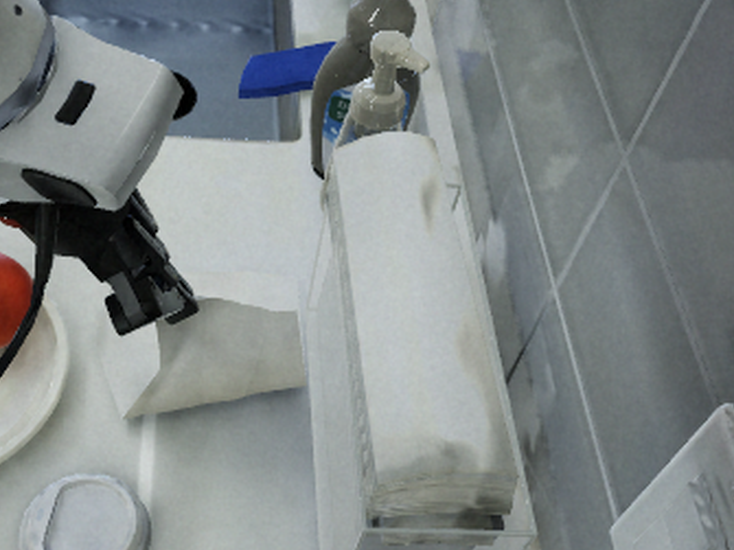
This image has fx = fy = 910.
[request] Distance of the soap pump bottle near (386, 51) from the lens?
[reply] 72.2cm
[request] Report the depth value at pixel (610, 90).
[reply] 50.3cm
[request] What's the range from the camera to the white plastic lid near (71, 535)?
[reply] 59.2cm
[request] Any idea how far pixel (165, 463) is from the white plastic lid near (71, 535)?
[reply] 9.1cm
